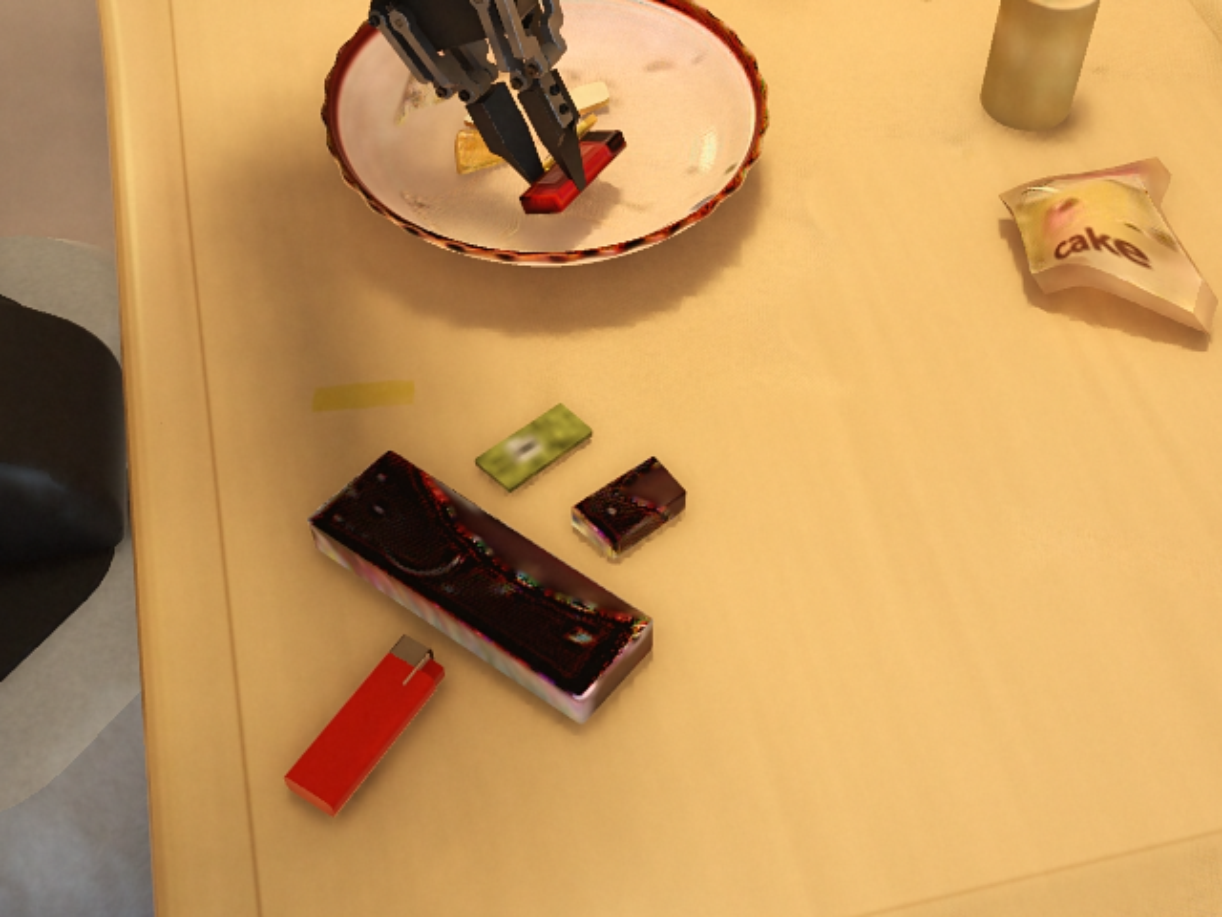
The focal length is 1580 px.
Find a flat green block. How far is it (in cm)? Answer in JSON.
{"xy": [508, 455], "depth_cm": 72.9}
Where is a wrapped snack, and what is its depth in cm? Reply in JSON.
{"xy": [1154, 272], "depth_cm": 75.9}
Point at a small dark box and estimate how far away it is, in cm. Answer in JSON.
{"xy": [610, 524], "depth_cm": 69.5}
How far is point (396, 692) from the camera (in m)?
0.646
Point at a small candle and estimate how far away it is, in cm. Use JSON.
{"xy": [1039, 98], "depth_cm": 84.8}
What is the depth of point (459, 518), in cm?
68.8
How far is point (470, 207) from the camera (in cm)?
81.1
